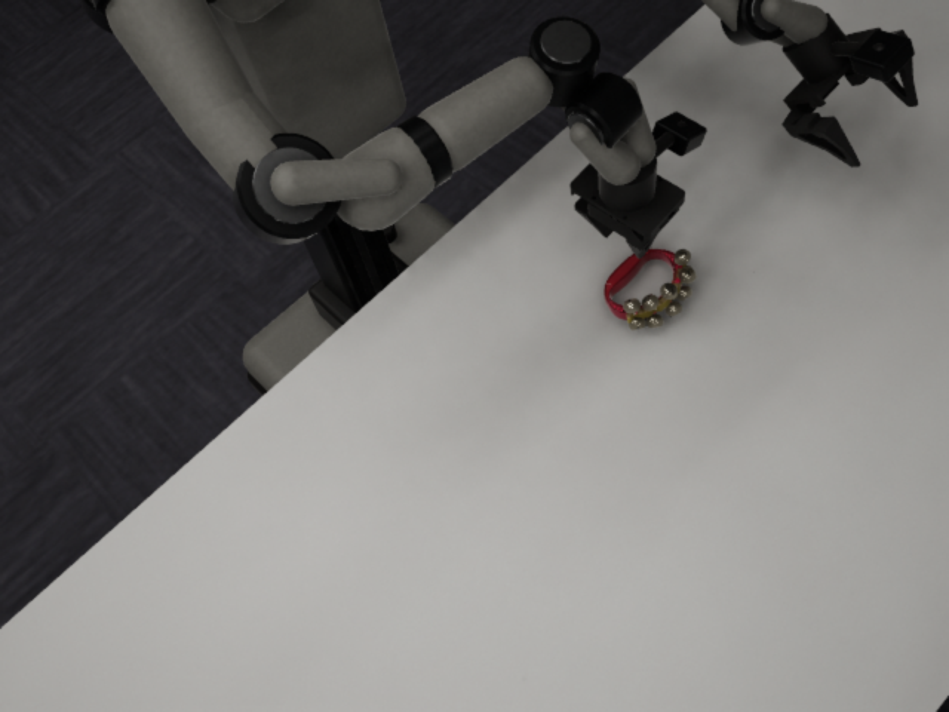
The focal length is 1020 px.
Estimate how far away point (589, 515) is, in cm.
104.6
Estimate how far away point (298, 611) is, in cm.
103.6
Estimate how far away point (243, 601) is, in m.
1.049
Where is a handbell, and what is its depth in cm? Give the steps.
Position in the image: (625, 273)
Edges: (605, 301), (696, 277)
Size in the image = √((696 - 605)² + (301 - 277)²) = 94 px
Actual size ≈ 10.4 cm
Distance from the camera = focal length · actual size / size in the image = 1020 · 10.4 / 94 = 112.9 cm
